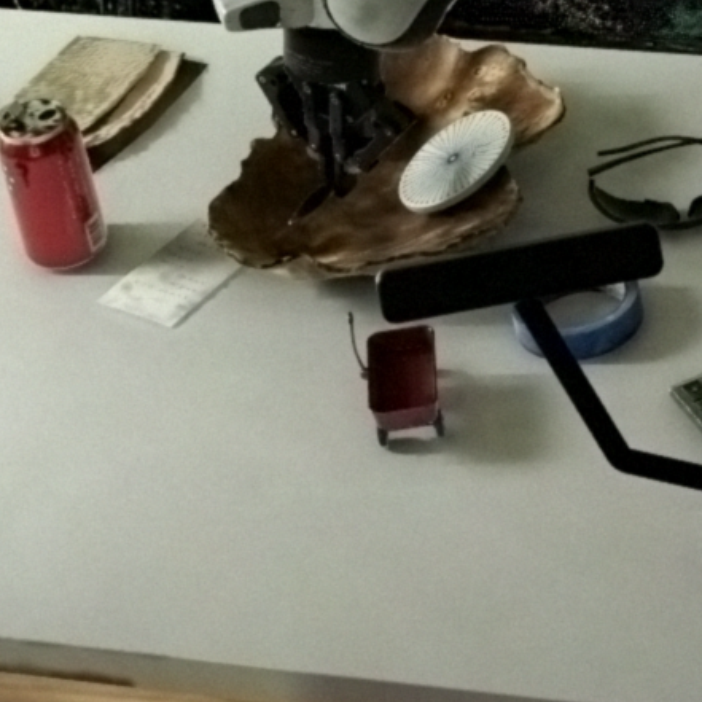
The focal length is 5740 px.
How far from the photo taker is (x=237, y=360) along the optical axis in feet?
14.012

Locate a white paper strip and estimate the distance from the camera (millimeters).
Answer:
[169, 284], 4366 millimeters

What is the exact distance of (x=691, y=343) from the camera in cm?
417.7

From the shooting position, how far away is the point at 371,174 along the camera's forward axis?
14.464ft

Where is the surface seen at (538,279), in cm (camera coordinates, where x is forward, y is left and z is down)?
(350.7, -11.5, -4.4)

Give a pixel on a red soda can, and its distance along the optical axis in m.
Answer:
[48,206], 4.371 m

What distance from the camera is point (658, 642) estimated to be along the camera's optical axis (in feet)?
12.818

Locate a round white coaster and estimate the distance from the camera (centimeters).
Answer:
(481, 139), 435.8 centimeters

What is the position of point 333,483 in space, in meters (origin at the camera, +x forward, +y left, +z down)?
(4.125, 0.013, 0.095)

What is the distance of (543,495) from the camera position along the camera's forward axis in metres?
4.064

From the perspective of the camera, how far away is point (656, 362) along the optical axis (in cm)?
416.7

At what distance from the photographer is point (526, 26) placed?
194.97 inches

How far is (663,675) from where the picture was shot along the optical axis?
3877 millimetres
